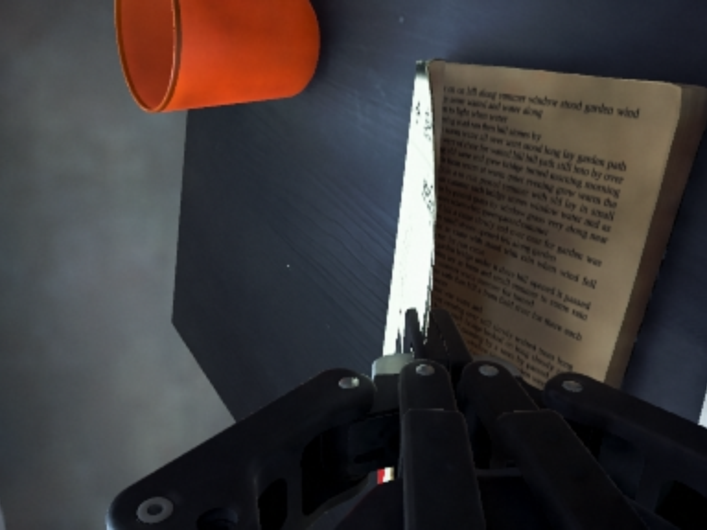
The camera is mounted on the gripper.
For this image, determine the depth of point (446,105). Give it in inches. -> About 8.1 inches.
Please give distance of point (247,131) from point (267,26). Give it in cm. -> About 11.4 centimetres.
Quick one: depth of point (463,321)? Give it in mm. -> About 216 millimetres.
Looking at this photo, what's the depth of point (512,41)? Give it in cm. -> About 19.5 centimetres.
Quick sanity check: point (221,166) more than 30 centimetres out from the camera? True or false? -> True.
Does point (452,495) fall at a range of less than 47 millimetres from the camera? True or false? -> False.
